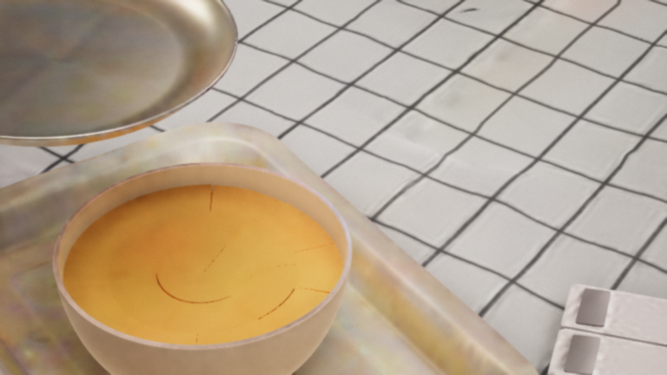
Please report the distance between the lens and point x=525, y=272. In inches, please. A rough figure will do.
25 in
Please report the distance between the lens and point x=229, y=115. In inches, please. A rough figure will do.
28 in
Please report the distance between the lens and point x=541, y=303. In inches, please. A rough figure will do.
24 in
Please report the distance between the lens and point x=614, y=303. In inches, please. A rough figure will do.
23 in
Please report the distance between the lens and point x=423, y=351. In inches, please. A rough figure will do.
23 in
